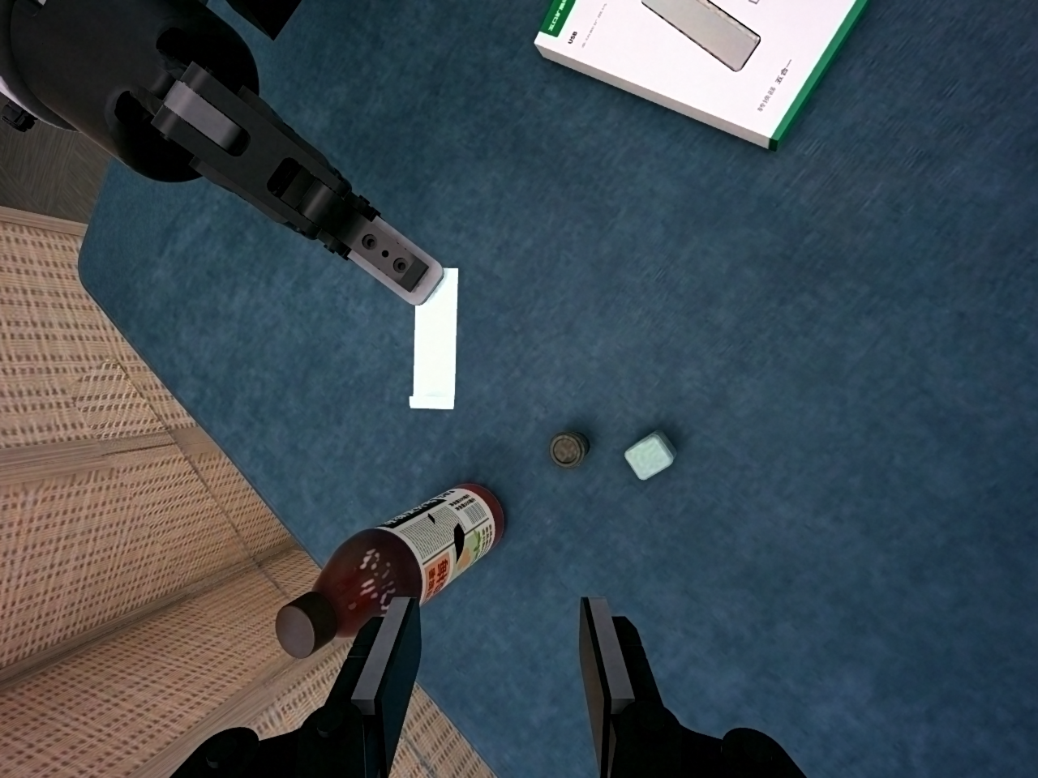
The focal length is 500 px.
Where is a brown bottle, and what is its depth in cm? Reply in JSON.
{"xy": [418, 547], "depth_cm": 33.0}
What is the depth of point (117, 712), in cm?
83.5
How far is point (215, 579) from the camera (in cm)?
132.2
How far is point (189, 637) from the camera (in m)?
1.057
